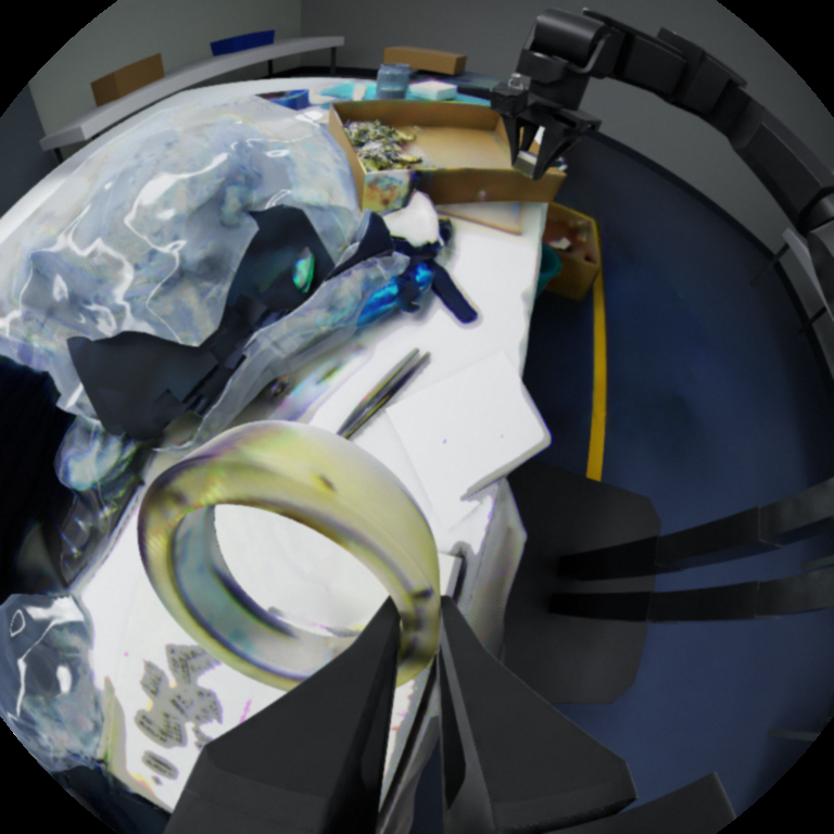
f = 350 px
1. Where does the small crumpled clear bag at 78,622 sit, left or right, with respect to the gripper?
left
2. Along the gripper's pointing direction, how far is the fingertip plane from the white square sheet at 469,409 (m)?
about 0.216 meters
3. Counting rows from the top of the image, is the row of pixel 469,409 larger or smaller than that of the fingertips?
smaller
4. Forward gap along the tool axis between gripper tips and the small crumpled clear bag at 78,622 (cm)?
about 2.7 centimeters
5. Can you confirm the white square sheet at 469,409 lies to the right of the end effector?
yes
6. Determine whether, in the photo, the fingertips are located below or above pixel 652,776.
above
